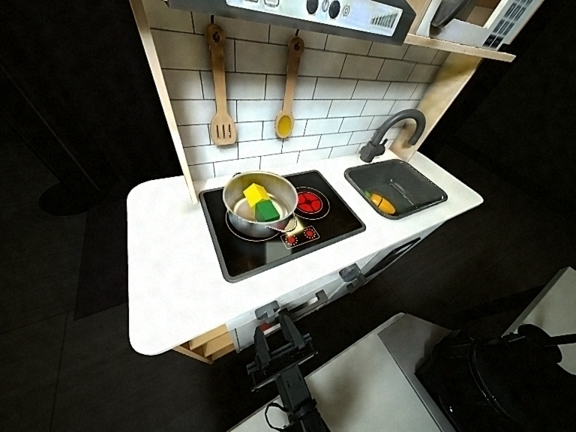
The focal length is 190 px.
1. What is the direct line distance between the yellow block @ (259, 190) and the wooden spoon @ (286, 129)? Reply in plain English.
distance from the yellow block @ (259, 190) to the wooden spoon @ (286, 129) is roughly 13.5 centimetres
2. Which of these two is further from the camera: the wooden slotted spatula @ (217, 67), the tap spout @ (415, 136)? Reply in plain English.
In this photo, of the wooden slotted spatula @ (217, 67) and the tap spout @ (415, 136), the more distant one is the tap spout.
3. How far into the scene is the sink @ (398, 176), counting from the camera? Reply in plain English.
In camera coordinates, the sink @ (398, 176) has a depth of 58.8 centimetres.
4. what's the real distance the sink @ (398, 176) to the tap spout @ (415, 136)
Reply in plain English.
The distance separating the sink @ (398, 176) and the tap spout @ (415, 136) is roughly 11.9 centimetres.
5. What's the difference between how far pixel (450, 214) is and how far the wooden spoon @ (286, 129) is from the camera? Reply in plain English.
The range offset of pixel (450, 214) beyond the wooden spoon @ (286, 129) is 8.6 centimetres.
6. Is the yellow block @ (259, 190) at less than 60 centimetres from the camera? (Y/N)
Y
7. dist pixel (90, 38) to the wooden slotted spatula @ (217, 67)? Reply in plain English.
The distance separating pixel (90, 38) and the wooden slotted spatula @ (217, 67) is roughly 82.9 centimetres.
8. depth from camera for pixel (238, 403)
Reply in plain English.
The camera is separated from pixel (238, 403) by 59.2 centimetres.
